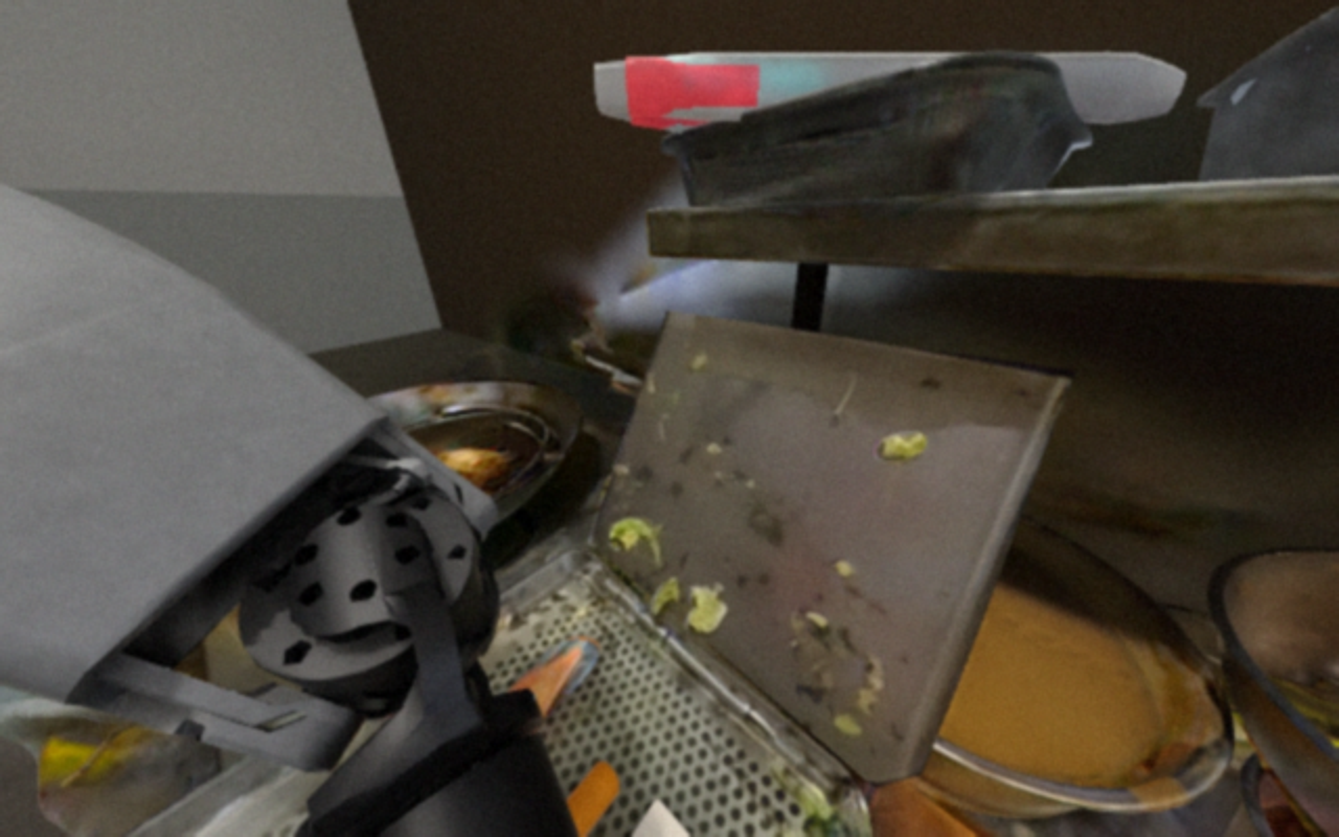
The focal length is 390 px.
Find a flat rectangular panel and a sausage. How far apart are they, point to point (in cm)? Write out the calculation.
Flat rectangular panel: at (850, 614), depth ≈ 24.6 cm
Sausage: at (586, 794), depth ≈ 23.6 cm
Offset across the image ≈ 19.5 cm
Depth offset = 24.6 - 23.6 = 1.0 cm
Total distance = √(offset across the image² + depth offset²) = √(19.5² + 1.0²) = 19.5 cm
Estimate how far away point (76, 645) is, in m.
0.081
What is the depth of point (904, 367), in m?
0.245
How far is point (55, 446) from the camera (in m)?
0.087
